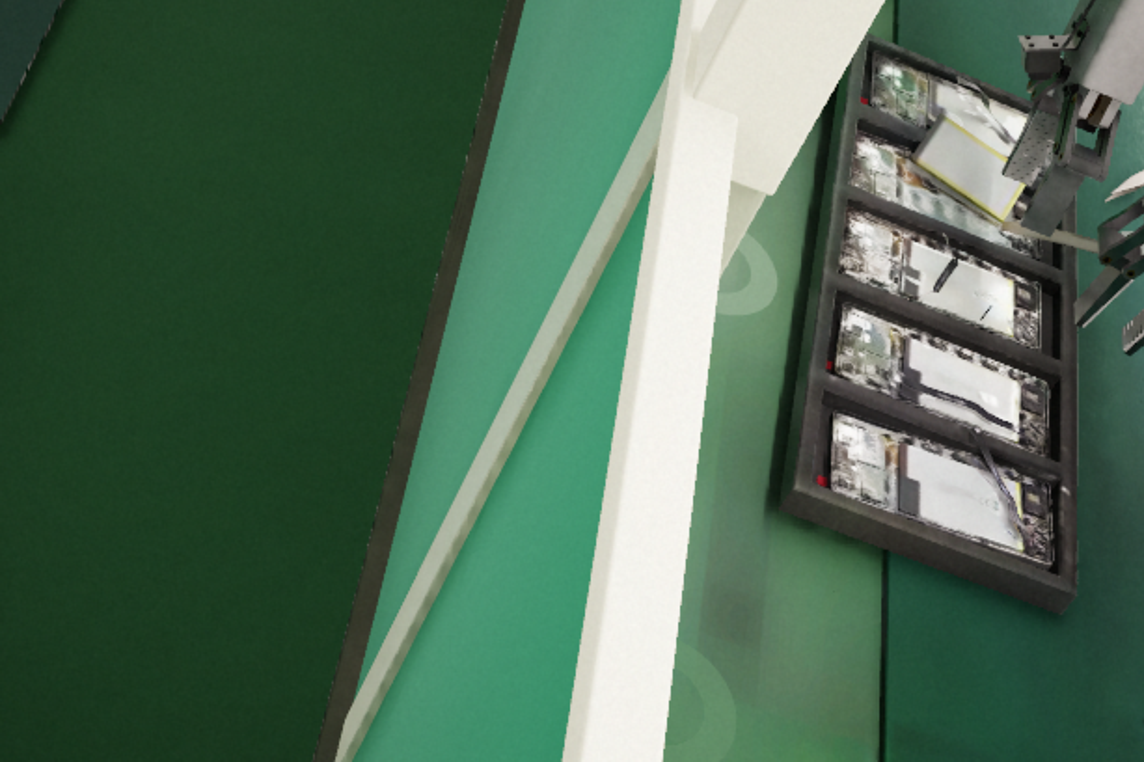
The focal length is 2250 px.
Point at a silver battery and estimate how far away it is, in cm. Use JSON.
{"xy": [986, 190], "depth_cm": 167.9}
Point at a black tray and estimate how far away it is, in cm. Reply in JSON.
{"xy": [830, 295], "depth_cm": 152.5}
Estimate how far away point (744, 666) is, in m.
1.318
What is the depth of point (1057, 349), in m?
1.593
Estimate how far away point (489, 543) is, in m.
0.942
